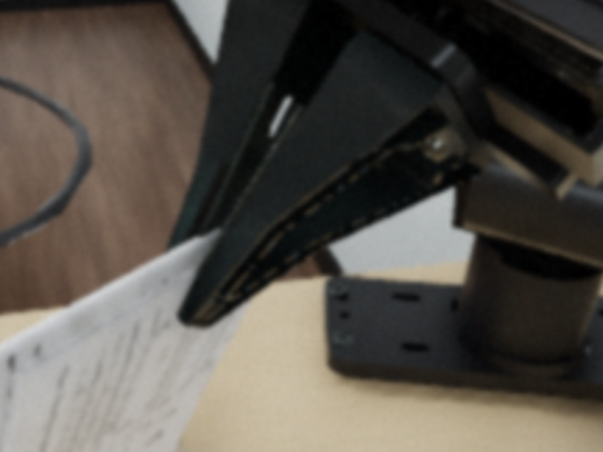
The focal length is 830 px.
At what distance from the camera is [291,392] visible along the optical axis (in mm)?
429

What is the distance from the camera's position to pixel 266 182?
175 millimetres

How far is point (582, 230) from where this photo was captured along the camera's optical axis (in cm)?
36.3

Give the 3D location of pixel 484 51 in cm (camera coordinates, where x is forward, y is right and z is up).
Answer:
(19.7, 4.1, 4.1)

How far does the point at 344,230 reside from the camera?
21.2 centimetres

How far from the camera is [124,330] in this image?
0.588 ft

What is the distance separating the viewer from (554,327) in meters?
0.422

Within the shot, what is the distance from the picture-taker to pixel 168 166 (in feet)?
6.633

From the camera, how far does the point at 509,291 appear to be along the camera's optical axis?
41.7 centimetres

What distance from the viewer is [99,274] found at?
1652mm

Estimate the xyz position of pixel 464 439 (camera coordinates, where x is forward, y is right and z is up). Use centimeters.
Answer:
(41.7, 7.4, -10.0)

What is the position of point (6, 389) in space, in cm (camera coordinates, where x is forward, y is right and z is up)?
(16.1, -5.9, -3.2)
